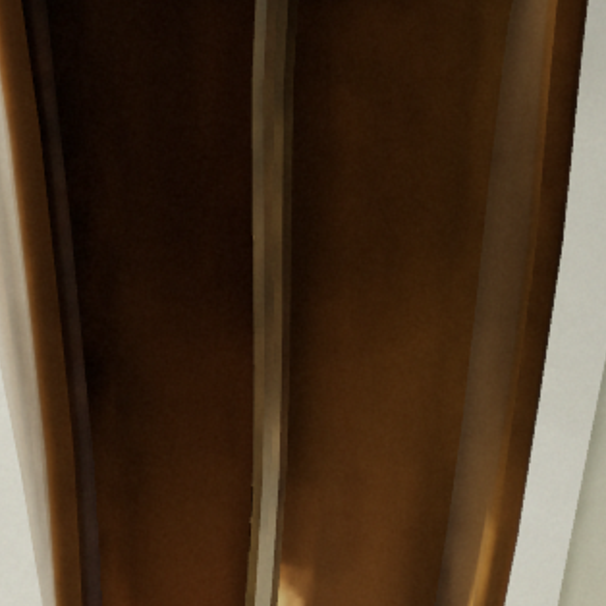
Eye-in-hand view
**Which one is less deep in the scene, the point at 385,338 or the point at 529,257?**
point at 529,257

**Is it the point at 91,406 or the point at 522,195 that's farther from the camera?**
point at 91,406

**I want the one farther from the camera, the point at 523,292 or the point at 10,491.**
point at 10,491

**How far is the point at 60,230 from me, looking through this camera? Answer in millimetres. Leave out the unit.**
91

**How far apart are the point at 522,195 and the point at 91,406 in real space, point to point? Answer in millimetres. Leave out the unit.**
55

